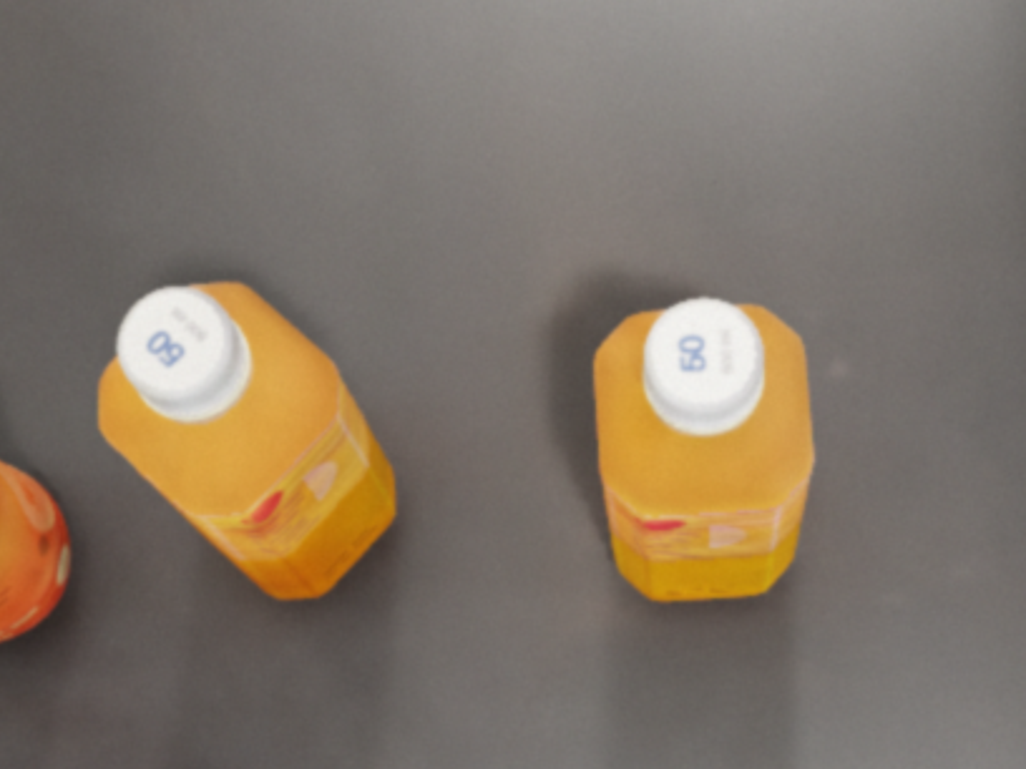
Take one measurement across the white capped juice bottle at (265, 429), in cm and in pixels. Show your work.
Actual span ≈ 6.3 cm
Endpoints: (181, 514), (334, 361)
Span in the image = √((334 - 181)² + (514 - 361)²) = 216 px
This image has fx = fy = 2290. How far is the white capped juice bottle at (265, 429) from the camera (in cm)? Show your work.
Distance from the camera = focal length · actual span / span in the image = 2290 · 6.3 / 216 = 66.8 cm
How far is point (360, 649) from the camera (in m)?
0.808
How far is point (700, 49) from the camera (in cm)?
85.7
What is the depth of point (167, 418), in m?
0.646
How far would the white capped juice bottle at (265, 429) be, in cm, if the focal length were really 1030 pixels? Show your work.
Distance from the camera = focal length · actual span / span in the image = 1030 · 6.3 / 216 = 30.0 cm
